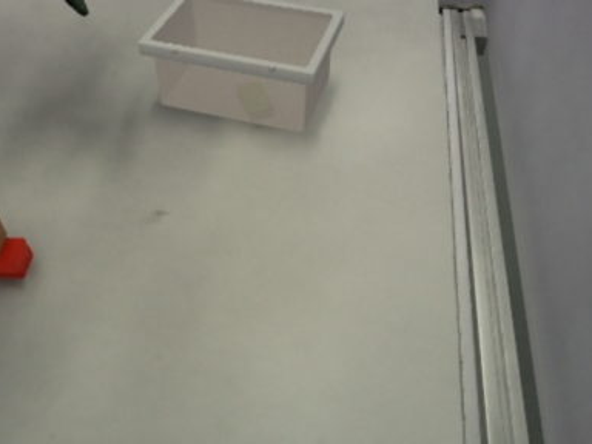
Looking at this photo, what's the depth of the red block at x=6, y=264 in centimeters? Tell me briefly. Roughly 45.1 cm.
How much more distant than point x=79, y=2 is point x=107, y=110 in centimeters? Tell me briefly. Estimated 13.8 cm.
which one is more distant point x=541, y=330 or point x=153, y=396
Tell me briefly. I think point x=541, y=330.
Could you estimate how far point x=3, y=56 is from the camera in centimeters? Tell me briefly. Roughly 69.3 cm.
Measure point x=79, y=2 to the red block at x=6, y=264, straight line. Give it in centimeters. Tell me briefly. I'd say 22.5 cm.
